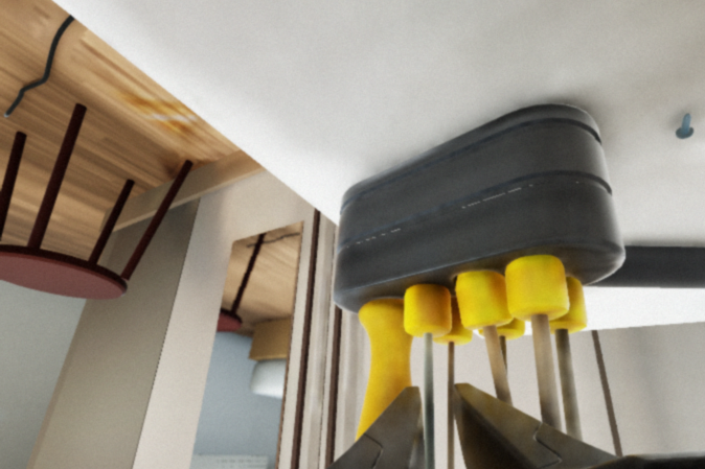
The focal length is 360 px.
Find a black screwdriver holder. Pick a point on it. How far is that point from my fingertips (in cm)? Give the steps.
Where the fingertips would meet: at (437, 403), depth ~ 10.7 cm
Black screwdriver holder: at (520, 163), depth ~ 9.9 cm
Ahead = object depth - fingertip depth = 9.9 - 10.7 = -0.8 cm
Right of the fingertips ~ 2.2 cm
Down from the fingertips ~ -6.8 cm
Straight-line distance = sqrt(ahead**2 + right**2 + down**2) = sqrt((-0.8)**2 + 2.2**2 + (-6.8)**2) = 7.2 cm
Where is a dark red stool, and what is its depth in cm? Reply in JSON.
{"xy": [25, 267], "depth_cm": 91.2}
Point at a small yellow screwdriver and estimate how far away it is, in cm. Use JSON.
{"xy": [539, 280], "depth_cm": 9.3}
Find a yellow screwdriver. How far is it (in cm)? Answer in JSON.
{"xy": [428, 311], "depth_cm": 11.3}
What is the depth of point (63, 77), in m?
0.921
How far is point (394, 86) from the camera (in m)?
0.100
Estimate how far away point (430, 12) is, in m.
0.082
